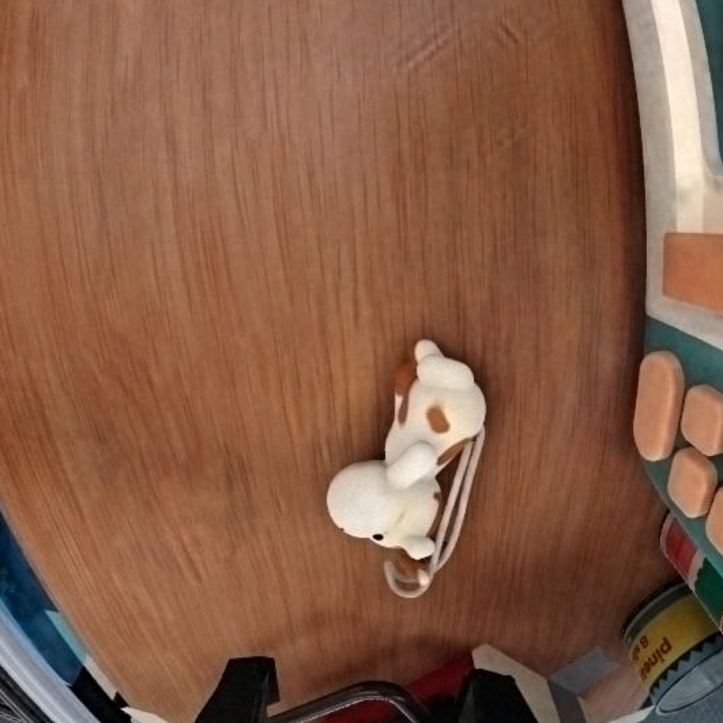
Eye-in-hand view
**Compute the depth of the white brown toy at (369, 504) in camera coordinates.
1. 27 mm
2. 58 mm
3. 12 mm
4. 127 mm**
4

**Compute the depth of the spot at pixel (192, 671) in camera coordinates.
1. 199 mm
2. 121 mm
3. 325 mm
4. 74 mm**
1

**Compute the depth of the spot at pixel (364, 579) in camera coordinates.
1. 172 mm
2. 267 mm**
1

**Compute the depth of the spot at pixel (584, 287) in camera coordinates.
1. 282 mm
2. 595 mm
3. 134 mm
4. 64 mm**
3

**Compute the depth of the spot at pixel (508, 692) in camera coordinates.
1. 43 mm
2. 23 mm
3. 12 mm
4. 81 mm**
4

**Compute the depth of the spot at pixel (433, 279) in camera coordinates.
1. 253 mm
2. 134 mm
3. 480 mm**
2

